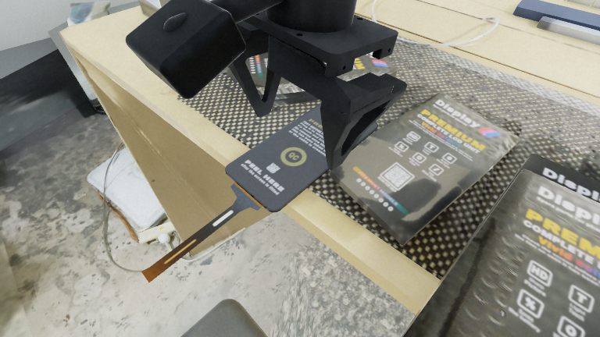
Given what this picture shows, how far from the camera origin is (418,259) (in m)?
0.231

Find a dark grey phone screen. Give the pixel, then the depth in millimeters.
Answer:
(243, 200), 263 millimeters

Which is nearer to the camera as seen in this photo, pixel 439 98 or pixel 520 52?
pixel 439 98

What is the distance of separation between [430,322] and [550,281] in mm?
76

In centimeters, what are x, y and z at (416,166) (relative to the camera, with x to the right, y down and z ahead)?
(10.7, -0.2, 27.9)

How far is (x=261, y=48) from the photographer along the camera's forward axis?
0.245 metres

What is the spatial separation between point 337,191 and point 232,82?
0.209 metres

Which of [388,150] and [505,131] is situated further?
[505,131]

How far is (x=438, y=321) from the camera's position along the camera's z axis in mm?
156

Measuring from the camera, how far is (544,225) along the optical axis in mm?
192

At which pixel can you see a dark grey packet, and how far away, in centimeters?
(434, 141), 30.1 centimeters

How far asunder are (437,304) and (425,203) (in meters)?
0.107

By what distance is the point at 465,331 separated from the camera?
15.2cm

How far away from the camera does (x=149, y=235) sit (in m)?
1.077

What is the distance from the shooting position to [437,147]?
29.6 cm

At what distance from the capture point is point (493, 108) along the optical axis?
0.353 m

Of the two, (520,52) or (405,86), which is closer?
(405,86)

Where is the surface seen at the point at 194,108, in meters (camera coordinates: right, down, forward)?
(-0.122, -0.070, 0.349)

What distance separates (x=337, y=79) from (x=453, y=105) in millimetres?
229
